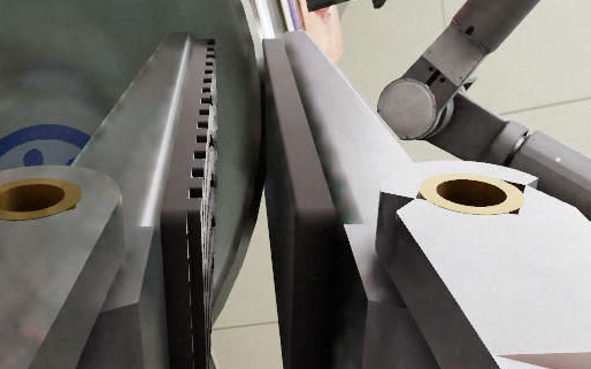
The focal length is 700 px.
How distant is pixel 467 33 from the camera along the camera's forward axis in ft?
2.603

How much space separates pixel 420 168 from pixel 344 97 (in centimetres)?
3.2

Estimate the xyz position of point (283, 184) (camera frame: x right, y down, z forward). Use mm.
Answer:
(-1, 0, 64)

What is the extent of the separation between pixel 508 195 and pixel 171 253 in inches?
0.96

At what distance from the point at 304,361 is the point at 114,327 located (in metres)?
0.023

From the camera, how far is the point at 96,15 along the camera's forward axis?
0.142 m

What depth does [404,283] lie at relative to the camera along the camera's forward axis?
3.8cm

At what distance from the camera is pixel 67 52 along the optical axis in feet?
0.490

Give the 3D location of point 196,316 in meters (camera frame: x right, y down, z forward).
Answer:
(-0.008, 0.011, 0.055)

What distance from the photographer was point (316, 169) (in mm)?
60

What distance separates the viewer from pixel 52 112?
152mm

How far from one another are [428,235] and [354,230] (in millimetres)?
11

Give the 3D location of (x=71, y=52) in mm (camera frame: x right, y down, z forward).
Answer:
(-48, -28, 149)

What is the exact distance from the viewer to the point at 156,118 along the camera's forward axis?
69 millimetres

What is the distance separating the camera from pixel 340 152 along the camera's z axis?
0.061 metres

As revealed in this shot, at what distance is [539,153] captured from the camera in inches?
32.00
